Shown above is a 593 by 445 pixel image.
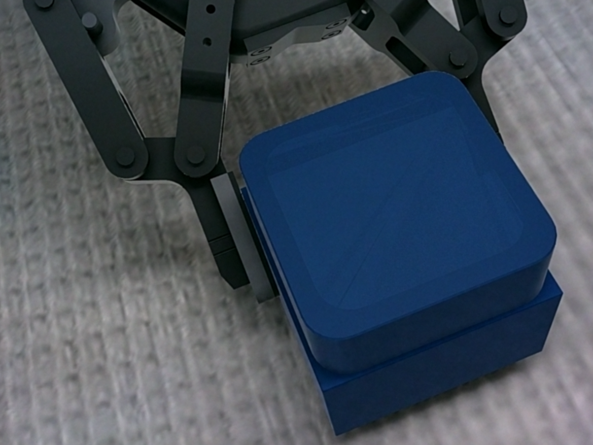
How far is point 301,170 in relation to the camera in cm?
18.9

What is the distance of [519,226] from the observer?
174 millimetres

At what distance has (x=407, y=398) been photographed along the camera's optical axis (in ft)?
0.687

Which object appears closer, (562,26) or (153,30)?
(562,26)

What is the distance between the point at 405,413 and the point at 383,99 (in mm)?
90

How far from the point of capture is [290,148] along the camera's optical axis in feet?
0.634

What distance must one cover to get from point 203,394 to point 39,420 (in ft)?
0.160

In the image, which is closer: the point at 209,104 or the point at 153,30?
the point at 209,104

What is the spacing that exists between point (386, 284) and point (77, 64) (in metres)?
0.106

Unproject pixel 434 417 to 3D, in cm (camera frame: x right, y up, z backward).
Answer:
(3.9, -5.6, -22.2)

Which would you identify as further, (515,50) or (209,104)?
(515,50)

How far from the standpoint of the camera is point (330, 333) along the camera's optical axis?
167 millimetres

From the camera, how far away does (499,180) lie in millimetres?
181

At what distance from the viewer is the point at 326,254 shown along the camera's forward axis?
0.177 metres

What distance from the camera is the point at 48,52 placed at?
21.3cm

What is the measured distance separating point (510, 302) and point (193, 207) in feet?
0.409

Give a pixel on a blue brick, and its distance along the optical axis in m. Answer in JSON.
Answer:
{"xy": [449, 240], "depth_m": 0.175}

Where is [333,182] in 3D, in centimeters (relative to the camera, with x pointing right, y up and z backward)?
(0.9, 0.9, -18.6)
